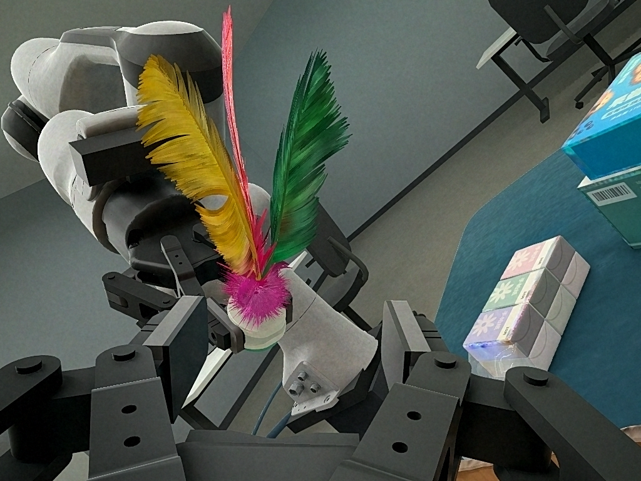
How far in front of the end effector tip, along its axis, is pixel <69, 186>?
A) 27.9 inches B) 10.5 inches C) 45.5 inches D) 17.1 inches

B

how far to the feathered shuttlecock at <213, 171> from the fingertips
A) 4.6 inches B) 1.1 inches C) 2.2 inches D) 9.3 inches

A

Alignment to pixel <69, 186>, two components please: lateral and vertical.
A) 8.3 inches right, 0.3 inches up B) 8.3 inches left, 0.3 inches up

B

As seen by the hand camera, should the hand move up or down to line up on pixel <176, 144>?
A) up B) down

A

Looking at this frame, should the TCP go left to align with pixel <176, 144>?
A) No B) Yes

B

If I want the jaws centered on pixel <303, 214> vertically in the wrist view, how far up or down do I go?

0.4 inches up

